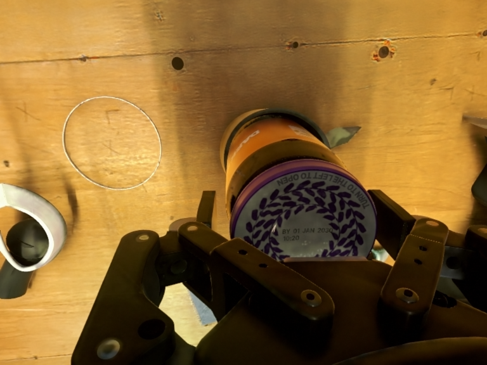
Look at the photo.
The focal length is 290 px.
Prompt: Does the point at column 106, row 230 lie on the left-hand or right-hand side of the gripper?
A: right B: left
Response: B

Prompt: How should the TCP move vertically in its camera image, up or down, to point straight at the open ring at column 338, row 138?
A: up B: down
Response: A

Prompt: distance gripper fingertips→the point at column 32, row 209?
A: 17.8 centimeters B: 7.8 centimeters C: 11.8 centimeters D: 26.7 centimeters
Response: A

